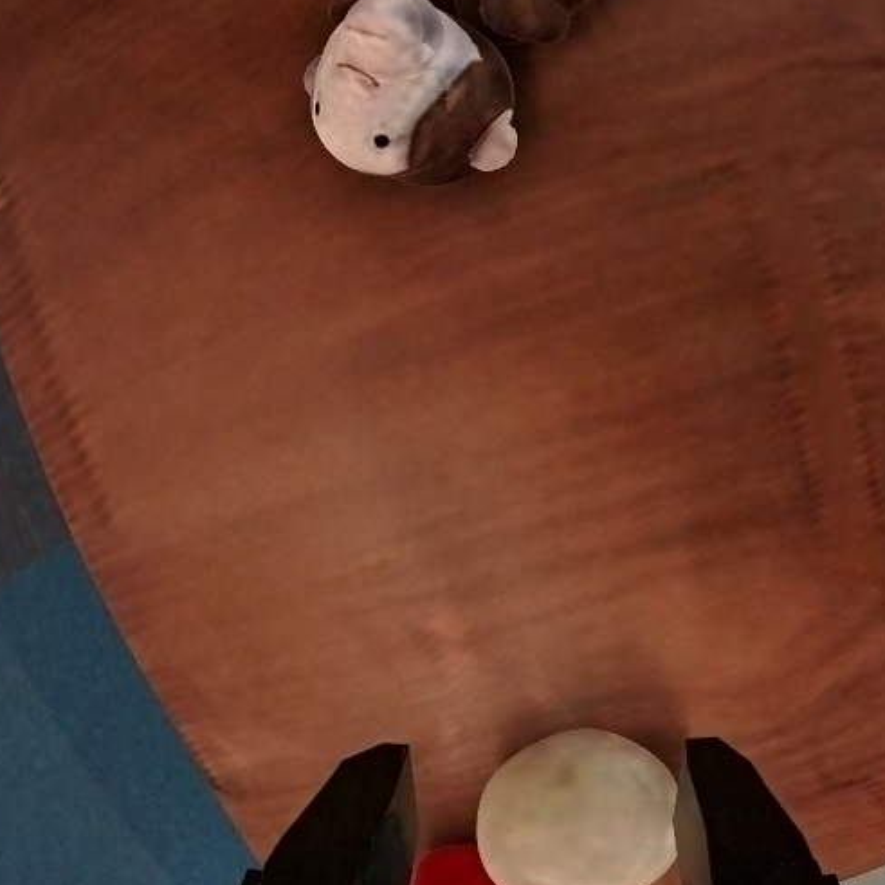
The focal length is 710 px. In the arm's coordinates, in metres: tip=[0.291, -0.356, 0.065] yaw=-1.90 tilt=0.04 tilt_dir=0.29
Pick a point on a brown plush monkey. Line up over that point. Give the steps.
Brown plush monkey: pixel (381, 54)
Where the gripper would land: (550, 668)
Error right in the image ≈ -0.026 m
Error up in the image ≈ 0.131 m
Image right, in the arm's axes = (cos(yaw), sin(yaw)) = (cos(-1.90), sin(-1.90)) = (-0.323, -0.946)
Image up, in the arm's axes = (-sin(yaw), cos(yaw)) = (0.946, -0.323)
Move = error right × image right + error up × image up = -0.026 × (-0.323, -0.946) + 0.131 × (0.946, -0.323) = (0.132, -0.018) m
Goal = tip + move = (0.291, -0.356) + (0.132, -0.018) = (0.423, -0.374) m
Distance to move = √(0.132² + (-0.018)²) = 0.133 m
Lined up to begin with (within 0.02 m)? 0.133 ≥ 0.02, so no
